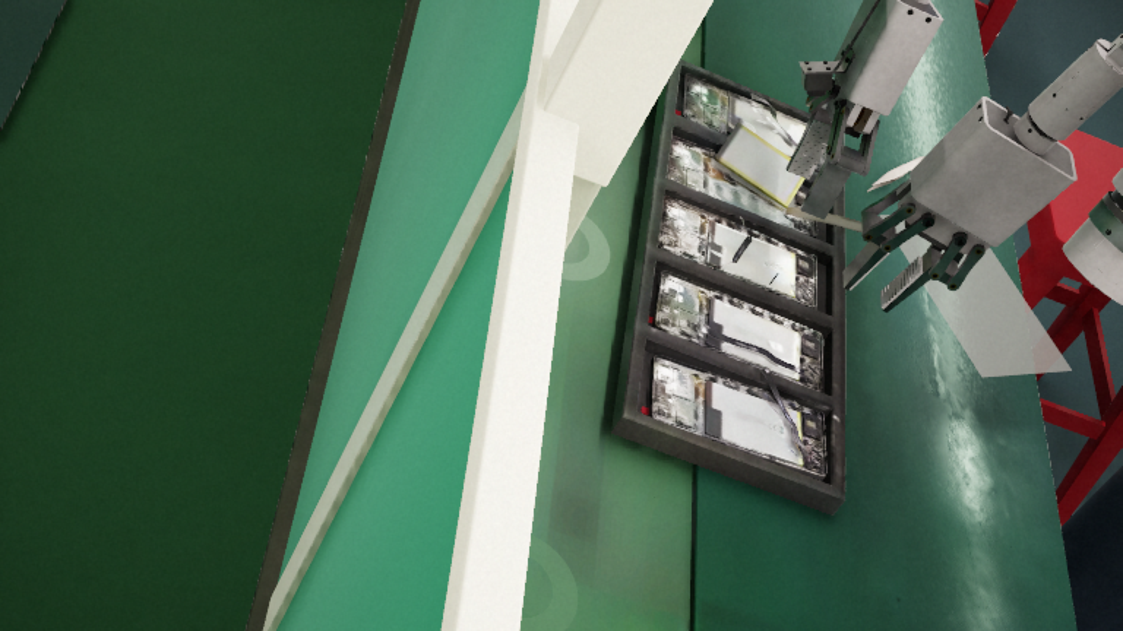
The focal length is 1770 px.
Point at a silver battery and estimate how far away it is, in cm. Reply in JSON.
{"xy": [774, 183], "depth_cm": 167.9}
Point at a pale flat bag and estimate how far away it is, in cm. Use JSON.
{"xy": [974, 308], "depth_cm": 170.7}
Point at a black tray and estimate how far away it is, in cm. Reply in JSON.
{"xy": [651, 265], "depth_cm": 152.5}
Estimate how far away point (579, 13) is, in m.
0.825
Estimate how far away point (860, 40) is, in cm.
150.7
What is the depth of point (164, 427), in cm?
124.5
